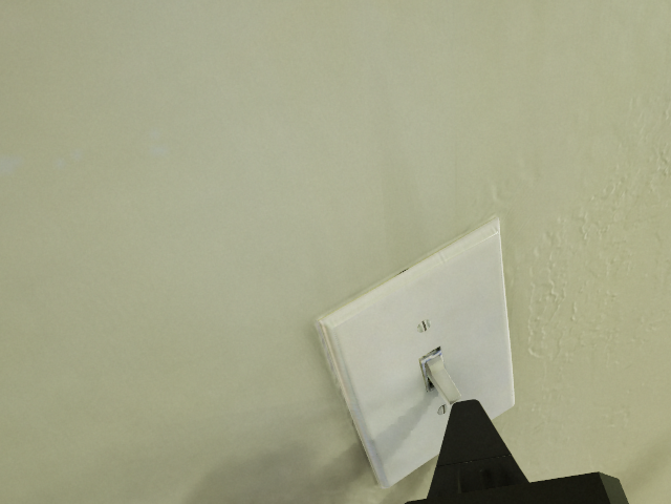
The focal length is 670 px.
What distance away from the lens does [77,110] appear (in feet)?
0.526

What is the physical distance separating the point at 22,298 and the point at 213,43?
8.6 centimetres

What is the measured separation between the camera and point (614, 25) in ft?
0.771

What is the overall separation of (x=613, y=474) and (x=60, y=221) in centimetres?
42.8

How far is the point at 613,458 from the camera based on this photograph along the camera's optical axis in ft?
1.490

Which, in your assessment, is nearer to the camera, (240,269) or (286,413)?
(240,269)

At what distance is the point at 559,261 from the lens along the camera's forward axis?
0.296m

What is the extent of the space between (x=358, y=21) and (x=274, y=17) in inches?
1.00

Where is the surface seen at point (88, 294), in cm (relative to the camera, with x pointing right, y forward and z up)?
(-7.0, 19.0, -1.2)

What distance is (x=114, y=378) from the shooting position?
0.692ft

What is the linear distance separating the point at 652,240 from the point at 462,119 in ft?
0.506

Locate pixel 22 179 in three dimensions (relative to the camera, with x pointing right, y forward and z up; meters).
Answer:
(-0.077, 0.163, 0.018)

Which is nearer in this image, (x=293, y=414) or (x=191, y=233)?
(x=191, y=233)

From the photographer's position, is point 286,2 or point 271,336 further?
point 271,336

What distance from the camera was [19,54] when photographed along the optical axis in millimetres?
148

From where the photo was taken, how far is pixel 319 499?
0.306 m

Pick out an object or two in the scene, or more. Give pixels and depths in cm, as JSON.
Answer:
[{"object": "light switch lever", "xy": [438, 374], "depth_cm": 28.7}]

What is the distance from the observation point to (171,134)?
176 mm
